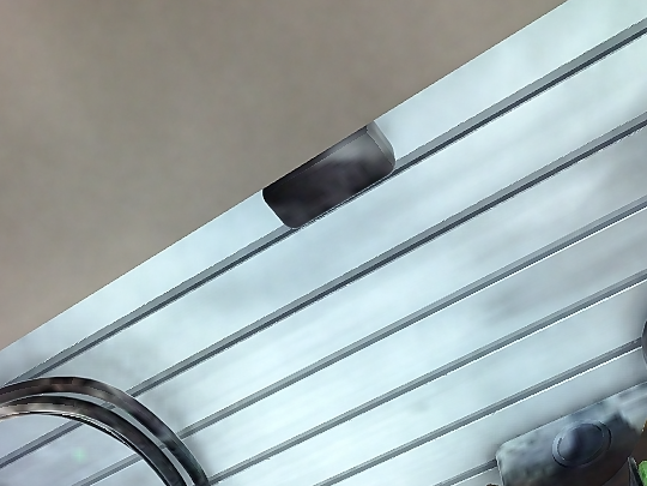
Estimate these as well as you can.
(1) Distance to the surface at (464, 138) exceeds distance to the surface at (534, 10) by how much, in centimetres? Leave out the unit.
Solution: 16.7
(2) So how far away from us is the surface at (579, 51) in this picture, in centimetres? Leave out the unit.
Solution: 27.8
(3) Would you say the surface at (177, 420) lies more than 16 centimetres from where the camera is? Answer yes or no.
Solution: yes
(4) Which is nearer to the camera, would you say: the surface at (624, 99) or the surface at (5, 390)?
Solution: surface at (624, 99)
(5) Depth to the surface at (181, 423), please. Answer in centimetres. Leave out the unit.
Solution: 36.9
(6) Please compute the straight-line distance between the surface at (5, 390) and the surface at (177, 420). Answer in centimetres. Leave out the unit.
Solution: 6.9
